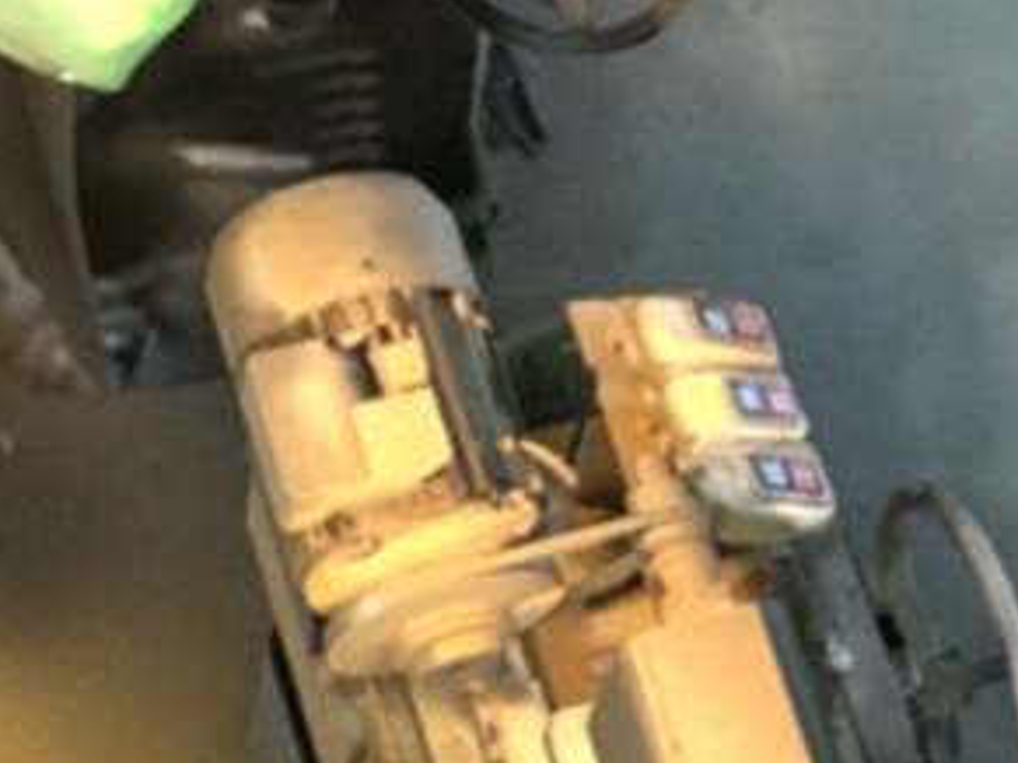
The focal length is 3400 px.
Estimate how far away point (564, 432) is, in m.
2.633
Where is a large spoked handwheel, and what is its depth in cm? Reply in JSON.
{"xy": [942, 743], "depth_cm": 273.6}
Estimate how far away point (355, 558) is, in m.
2.296
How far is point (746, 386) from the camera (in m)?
2.468
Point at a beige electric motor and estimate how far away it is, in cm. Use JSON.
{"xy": [418, 593], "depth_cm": 227.5}
